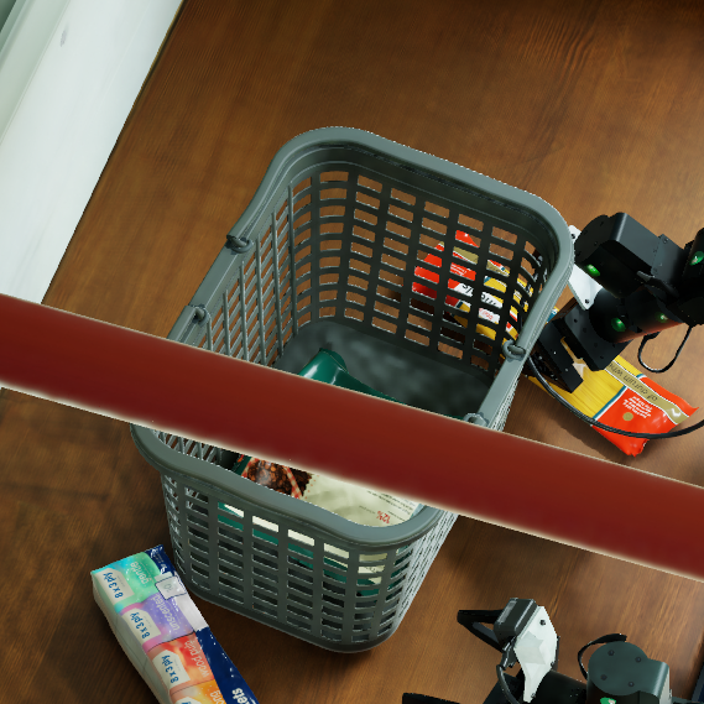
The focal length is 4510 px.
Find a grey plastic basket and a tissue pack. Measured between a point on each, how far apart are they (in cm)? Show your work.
Grey plastic basket: at (446, 376), depth ≈ 442.6 cm
Tissue pack: at (162, 622), depth ≈ 419.5 cm
Difference across the image ≈ 35.6 cm
Depth difference = 442.6 - 419.5 = 23.1 cm
Distance = √(difference across the image² + depth difference²) = √(35.6² + 23.1²) = 42.4 cm
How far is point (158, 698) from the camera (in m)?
4.20
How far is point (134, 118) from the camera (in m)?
4.62
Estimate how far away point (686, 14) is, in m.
4.76
